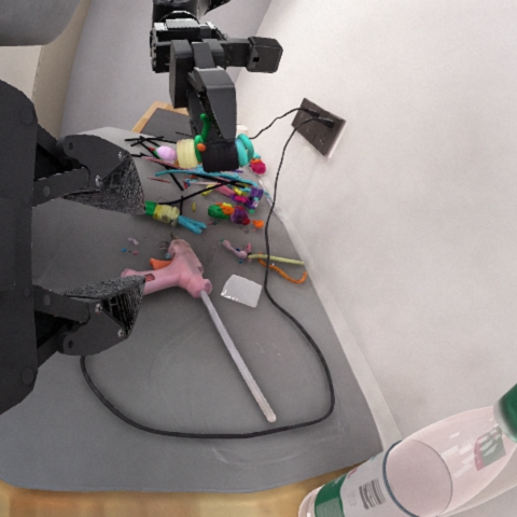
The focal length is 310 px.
Which is closer to the gripper's fingertips, the dark grey power cord @ <115, 411> or the black doll @ <215, 162>?
=> the black doll
Which is closer to the gripper's fingertips, the point at <213, 139> or the glossy whitish square @ <250, 294>?
=> the point at <213, 139>
Which is closer to the gripper's fingertips, the point at <239, 452> or the point at <143, 453>?
=> the point at <143, 453>
I'd like the distance from the camera to the pink hot glue gun @ <190, 274>. Don't use digits.
=> thirty-seven centimetres
